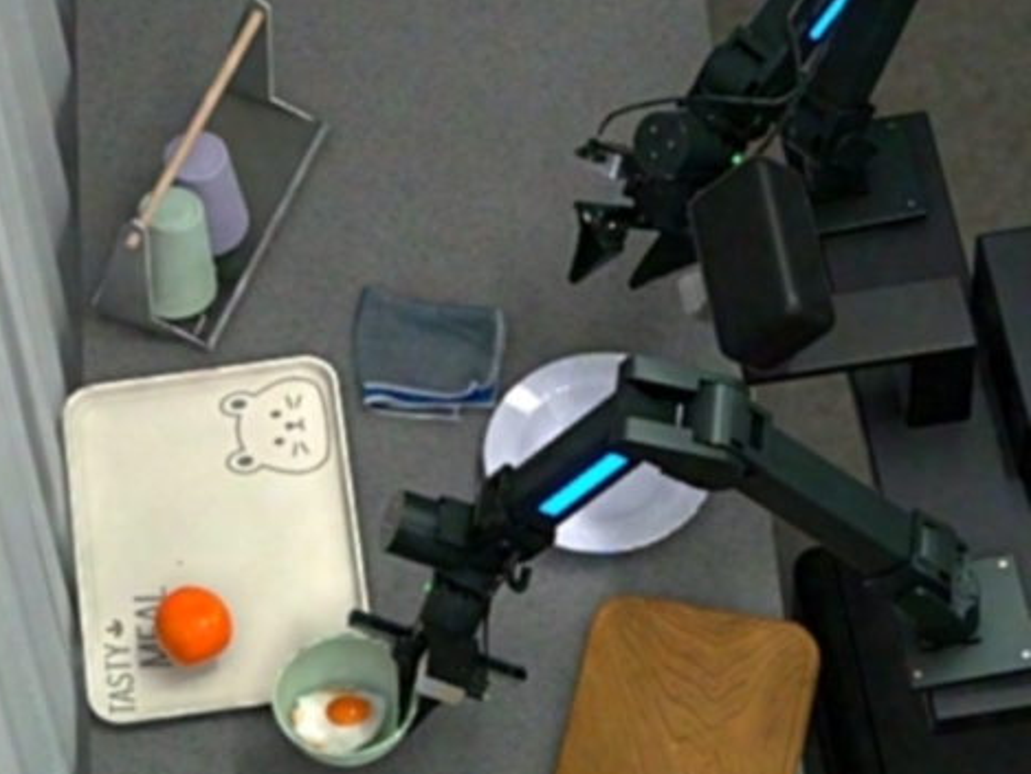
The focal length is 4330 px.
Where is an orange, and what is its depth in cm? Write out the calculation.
Position in the image: (183, 610)
Edge pixels: (165, 597), (220, 652)
Size in pixels = sqrt((220 - 165)^2 + (652 - 597)^2) = 78 px
Real size ≈ 7.4 cm
Depth = focal length * real size / size in pixels = 4330 * 7.4 / 78 = 410.8 cm
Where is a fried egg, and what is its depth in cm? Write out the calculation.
Position in the image: (322, 713)
Edge pixels: (290, 720), (382, 720)
Size in pixels = 382 - 290 = 92 px
Real size ≈ 8.7 cm
Depth = focal length * real size / size in pixels = 4330 * 8.7 / 92 = 409.5 cm
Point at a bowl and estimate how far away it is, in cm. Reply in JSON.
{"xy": [326, 667], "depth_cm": 401.4}
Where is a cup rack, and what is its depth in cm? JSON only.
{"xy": [269, 157], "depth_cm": 442.7}
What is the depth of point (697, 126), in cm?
393.4
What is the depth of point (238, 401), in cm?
427.3
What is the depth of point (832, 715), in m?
4.664
